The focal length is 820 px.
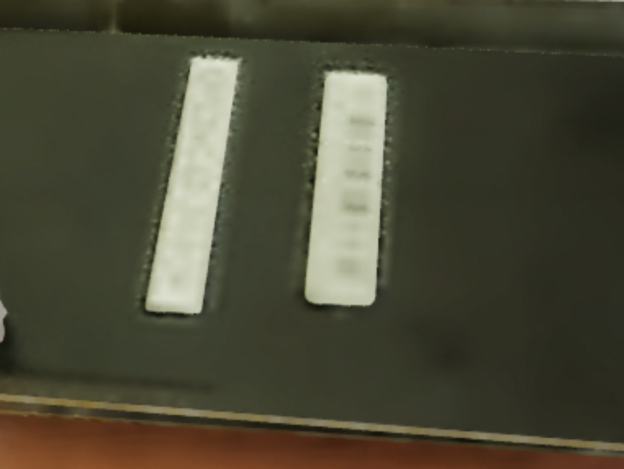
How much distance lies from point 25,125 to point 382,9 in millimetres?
68

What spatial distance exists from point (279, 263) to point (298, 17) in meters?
0.052

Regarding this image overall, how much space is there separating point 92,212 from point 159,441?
49mm

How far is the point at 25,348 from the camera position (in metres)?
0.123

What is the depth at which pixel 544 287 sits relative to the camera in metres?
0.126

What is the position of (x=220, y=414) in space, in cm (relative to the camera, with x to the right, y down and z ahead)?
(-1.4, 2.7, 12.3)

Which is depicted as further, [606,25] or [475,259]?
[606,25]

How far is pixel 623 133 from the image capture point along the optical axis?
0.452ft

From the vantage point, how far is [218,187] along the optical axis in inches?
5.25

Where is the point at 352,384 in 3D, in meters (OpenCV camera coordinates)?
(0.006, 0.022, 0.120)

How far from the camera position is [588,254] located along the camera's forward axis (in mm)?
129

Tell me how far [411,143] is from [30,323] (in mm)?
68

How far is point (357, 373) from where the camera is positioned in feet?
0.397

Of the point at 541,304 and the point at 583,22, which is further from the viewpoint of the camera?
the point at 583,22

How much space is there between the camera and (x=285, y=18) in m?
0.154

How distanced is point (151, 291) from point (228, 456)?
0.045 m

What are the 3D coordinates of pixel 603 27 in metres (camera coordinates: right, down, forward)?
(0.053, -0.038, 0.151)

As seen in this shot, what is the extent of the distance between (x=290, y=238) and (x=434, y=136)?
0.030m

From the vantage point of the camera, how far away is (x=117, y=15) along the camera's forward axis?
15.5 cm

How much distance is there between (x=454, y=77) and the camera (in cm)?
14.3
